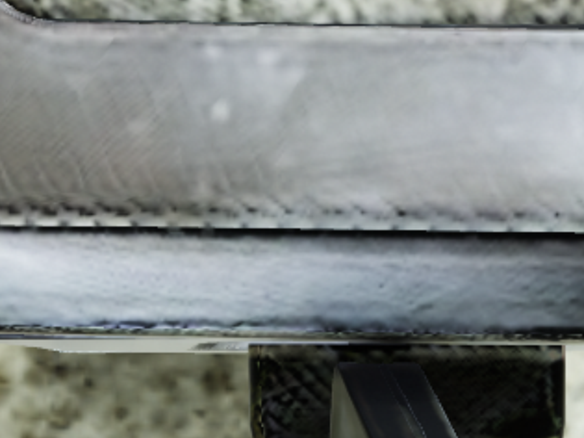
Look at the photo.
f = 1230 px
(1) How far would I have to move to get from point (555,147) to point (151,13) in a straight line (centimetres)?
Solution: 4.9 cm.
(2) From the camera, how far is point (444,77) (centimetres)?
Solution: 13.9 cm.
(3) What depth would a depth sensor at the camera report for point (555,147) (centimetres)?
Solution: 13.8 cm.
(4) distance from point (236,138) to point (167,69) (centimetres)?
Solution: 1.1 cm.
(5) Quick one: depth of point (164,71) (centimetres)?
Solution: 13.6 cm.
(6) Find the depth of point (236,138). (Unit: centimetres)
Solution: 13.5 cm.
(7) Estimate how far from the lens point (167,69) is. (Unit: centimetres)
Solution: 13.6 cm.
(8) Point (151,13) is how far from the camera (centimetres)?
Solution: 14.6 cm.
